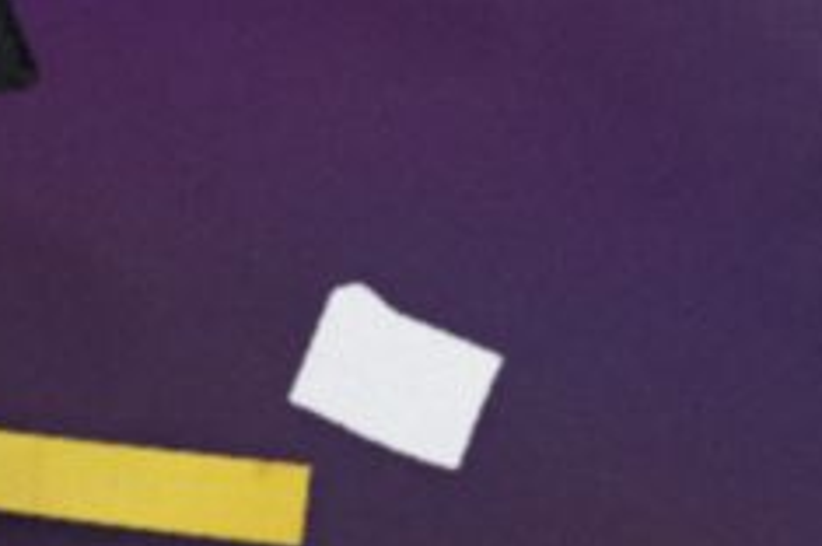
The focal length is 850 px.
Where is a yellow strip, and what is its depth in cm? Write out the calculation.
Pixel: (124, 498)
Endpoints: (53, 517), (62, 437)
Span in pixels = √((62 - 53)² + (517 - 437)²) = 81 px
Real span ≈ 2.6 cm
Depth = focal length · real span / span in pixels = 850 · 2.6 / 81 = 27.3 cm
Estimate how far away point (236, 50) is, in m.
0.26
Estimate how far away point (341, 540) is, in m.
0.26
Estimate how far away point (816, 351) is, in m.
0.28
